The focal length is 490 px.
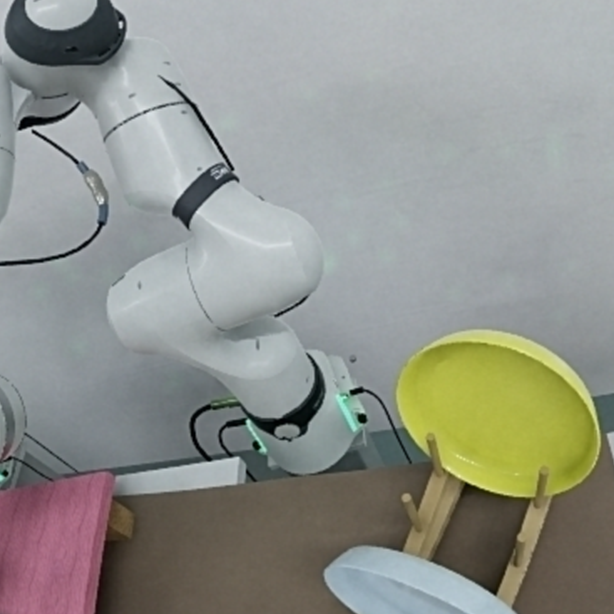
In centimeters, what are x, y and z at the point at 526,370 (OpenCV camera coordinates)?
(17.0, 4.4, 35.1)

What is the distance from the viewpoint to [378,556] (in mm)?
301

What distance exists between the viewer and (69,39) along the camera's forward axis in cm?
37.2

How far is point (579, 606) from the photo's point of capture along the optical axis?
0.369 meters

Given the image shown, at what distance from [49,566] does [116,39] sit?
622 mm

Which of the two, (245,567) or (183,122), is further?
(245,567)

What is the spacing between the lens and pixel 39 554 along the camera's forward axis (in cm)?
52.8

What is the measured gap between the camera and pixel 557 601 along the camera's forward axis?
382 mm

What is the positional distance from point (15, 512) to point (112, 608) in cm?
21.2

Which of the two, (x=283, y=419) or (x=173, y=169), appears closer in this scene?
(x=173, y=169)

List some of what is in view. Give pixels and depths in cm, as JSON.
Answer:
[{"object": "yellow plate", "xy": [512, 380], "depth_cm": 36.4}]

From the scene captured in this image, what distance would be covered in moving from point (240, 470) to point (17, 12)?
24.19 inches

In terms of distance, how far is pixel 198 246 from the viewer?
48.5 centimetres

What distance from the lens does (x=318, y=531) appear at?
0.534 m

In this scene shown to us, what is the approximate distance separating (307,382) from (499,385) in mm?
296

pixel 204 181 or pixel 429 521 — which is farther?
pixel 204 181

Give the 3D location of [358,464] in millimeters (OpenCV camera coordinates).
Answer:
(86, 258, 772)

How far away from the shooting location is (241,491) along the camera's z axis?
61.1 cm
